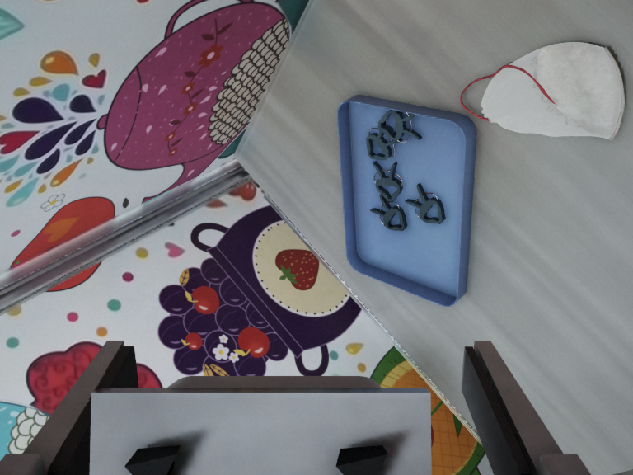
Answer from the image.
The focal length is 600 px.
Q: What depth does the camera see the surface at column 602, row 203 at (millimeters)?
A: 638 millimeters
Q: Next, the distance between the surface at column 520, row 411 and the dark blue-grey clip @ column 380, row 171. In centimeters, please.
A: 69.7 centimeters
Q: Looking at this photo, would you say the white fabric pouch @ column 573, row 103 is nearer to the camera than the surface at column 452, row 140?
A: Yes
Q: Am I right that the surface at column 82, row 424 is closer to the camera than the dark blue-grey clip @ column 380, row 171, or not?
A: Yes
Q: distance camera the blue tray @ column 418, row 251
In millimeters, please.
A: 840 millimeters
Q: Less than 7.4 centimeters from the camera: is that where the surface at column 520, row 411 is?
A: No
